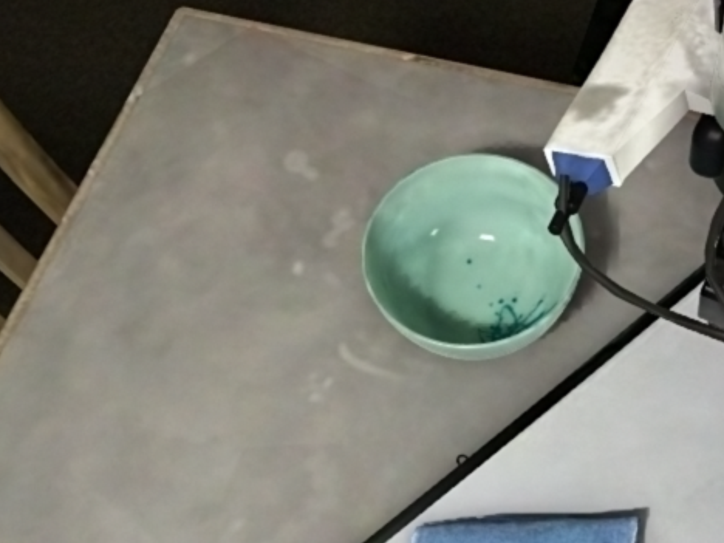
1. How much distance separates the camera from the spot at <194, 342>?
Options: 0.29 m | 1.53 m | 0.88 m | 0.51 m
0.88 m
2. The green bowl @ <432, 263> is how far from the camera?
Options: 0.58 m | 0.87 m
0.87 m
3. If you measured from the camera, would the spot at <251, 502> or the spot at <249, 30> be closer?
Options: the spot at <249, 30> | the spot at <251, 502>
the spot at <251, 502>
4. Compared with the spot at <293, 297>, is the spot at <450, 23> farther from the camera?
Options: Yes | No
Yes
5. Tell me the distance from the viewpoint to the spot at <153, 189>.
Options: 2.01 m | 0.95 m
0.95 m
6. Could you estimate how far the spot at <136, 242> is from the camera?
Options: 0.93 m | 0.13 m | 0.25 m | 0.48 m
0.93 m
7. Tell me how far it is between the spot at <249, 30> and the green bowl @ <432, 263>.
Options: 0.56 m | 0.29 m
0.29 m
